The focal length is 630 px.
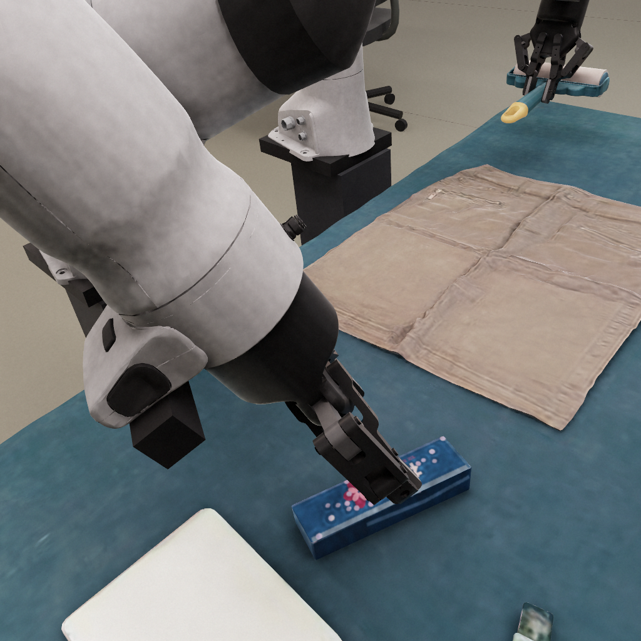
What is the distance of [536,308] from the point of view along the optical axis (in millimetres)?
808

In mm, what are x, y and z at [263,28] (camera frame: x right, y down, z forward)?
(-24, -123, 267)

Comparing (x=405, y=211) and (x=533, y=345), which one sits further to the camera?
(x=405, y=211)

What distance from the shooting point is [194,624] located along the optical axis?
0.526m

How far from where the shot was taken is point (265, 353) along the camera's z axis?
313 millimetres

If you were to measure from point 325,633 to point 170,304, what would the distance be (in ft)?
1.171

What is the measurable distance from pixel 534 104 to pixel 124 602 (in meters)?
0.959

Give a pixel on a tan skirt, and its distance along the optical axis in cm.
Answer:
(556,288), 83.3 cm

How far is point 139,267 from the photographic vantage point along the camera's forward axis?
0.265 metres

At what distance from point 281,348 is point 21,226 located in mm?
129

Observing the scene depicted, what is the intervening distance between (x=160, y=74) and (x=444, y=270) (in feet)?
2.162

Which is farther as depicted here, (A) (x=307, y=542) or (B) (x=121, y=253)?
(A) (x=307, y=542)

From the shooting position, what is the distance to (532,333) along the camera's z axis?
774 millimetres

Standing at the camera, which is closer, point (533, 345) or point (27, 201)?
point (27, 201)

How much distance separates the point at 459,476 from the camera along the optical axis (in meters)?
0.587

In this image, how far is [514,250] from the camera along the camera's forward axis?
2.991 feet

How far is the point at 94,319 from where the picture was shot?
38.66 inches

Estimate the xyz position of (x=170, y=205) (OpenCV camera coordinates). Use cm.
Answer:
(-6.1, -4.6, 25.6)
